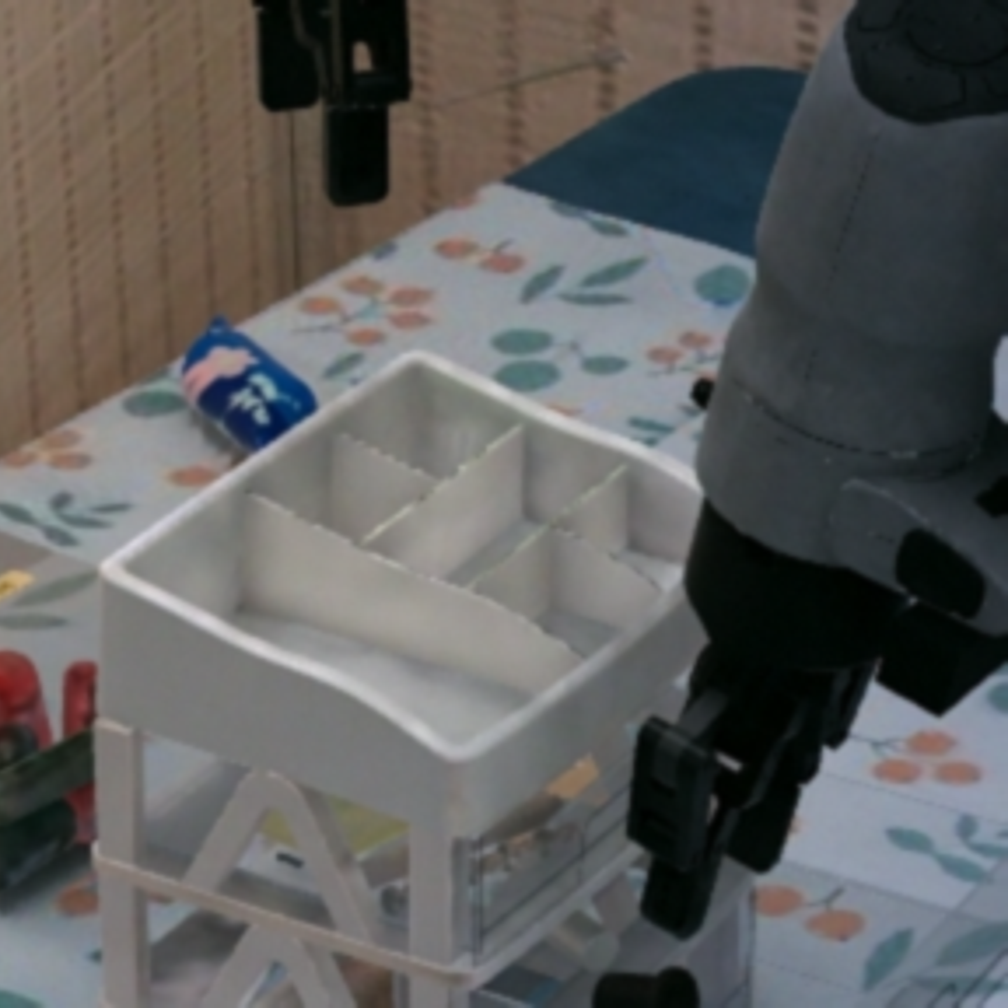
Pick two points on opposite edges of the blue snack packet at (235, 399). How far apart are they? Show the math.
Real span ≈ 4.1 cm
Edges: (215, 423), (272, 357)
Span in the image = sqrt((272 - 215)^2 + (423 - 357)^2) = 87 px
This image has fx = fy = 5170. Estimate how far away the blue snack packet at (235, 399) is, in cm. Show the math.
Depth = focal length * real span / span in the image = 5170 * 4.1 / 87 = 243.6 cm
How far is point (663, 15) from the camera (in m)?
2.967
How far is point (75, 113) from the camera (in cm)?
277.5
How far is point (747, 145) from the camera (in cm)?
274.5
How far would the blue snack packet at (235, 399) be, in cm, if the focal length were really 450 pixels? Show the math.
Depth = focal length * real span / span in the image = 450 * 4.1 / 87 = 21.2 cm
